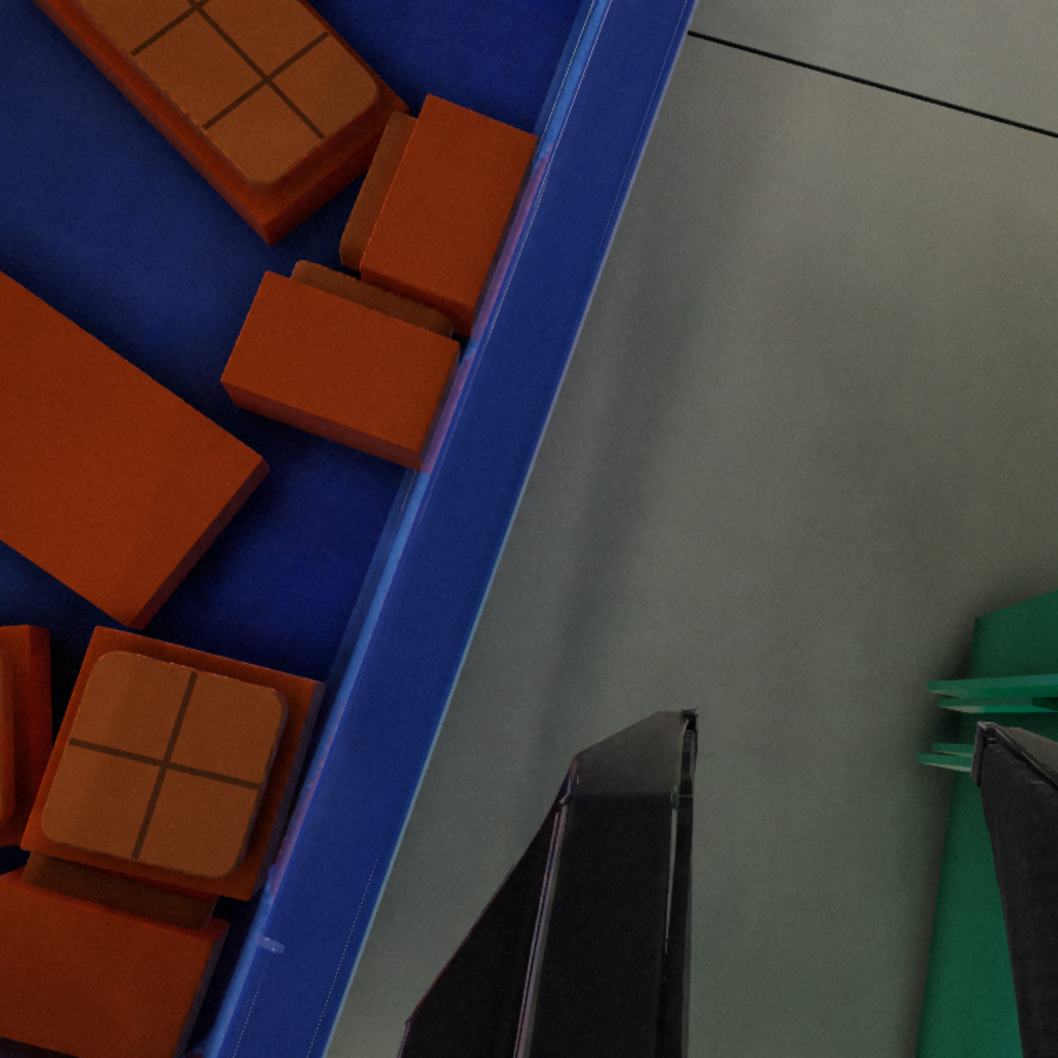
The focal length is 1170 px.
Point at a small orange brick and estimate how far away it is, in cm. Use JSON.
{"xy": [305, 351], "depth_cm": 18.0}
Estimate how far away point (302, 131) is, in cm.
18.7
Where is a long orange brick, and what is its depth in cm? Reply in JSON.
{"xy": [48, 469], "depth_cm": 17.3}
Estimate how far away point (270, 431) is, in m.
0.19
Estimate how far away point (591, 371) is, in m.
0.21
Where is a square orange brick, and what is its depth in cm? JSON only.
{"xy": [215, 729], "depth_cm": 16.3}
